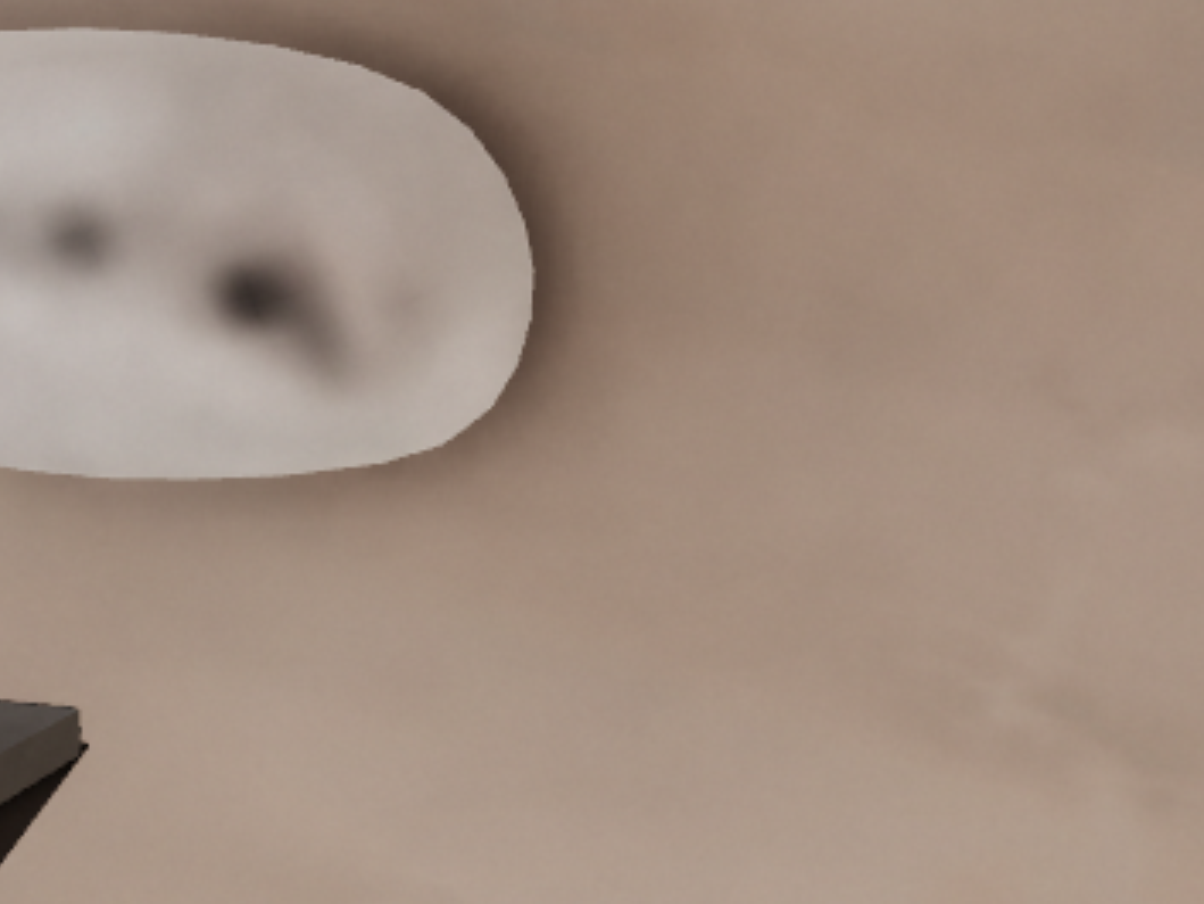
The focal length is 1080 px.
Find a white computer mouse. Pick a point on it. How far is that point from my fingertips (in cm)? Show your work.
Where the fingertips would meet: pixel (88, 305), depth ≈ 15.4 cm
White computer mouse: pixel (107, 260), depth ≈ 13.5 cm
Forward = object depth - fingertip depth = 13.5 - 15.4 = -1.9 cm
Right of the fingertips ≈ 1.3 cm
Down from the fingertips ≈ -0.3 cm
Straight-line distance = √(forward² + right² + down²) = √((-1.9)² + 1.3² + (-0.3)²) = 2.3 cm
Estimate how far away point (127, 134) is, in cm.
13.2
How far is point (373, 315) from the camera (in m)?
0.139
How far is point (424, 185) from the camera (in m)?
0.140
